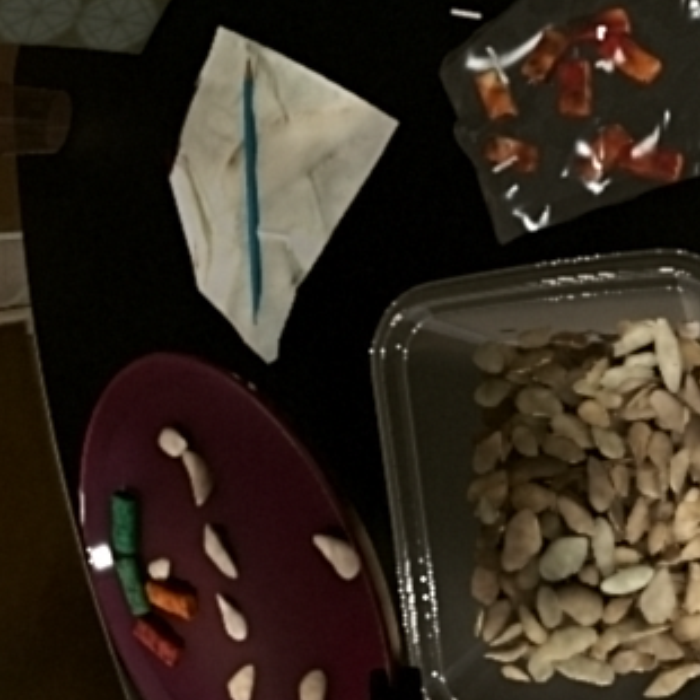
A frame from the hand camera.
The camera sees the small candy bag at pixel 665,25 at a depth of 7.5 inches.
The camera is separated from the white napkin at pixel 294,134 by 13.3 inches.
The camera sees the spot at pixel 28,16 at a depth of 13.9 inches.
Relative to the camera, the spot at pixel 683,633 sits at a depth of 7.4 inches.
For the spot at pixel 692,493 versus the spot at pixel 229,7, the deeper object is the spot at pixel 229,7.
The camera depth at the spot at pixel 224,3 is 14.9 inches.
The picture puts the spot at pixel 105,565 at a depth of 10.4 inches.
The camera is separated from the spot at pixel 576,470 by 8.5 inches.
